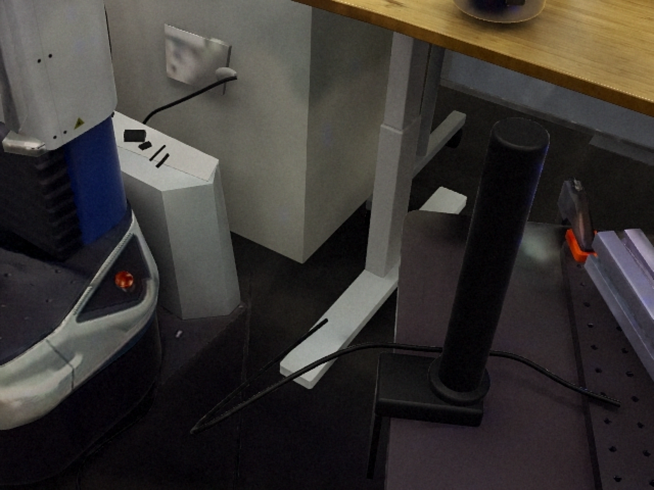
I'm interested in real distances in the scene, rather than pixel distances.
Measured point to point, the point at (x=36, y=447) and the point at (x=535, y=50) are 968 mm apart.
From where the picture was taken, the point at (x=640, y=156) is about 1670 mm away.
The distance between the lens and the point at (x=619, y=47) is 905 mm.
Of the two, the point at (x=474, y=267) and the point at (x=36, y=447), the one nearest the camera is the point at (x=474, y=267).
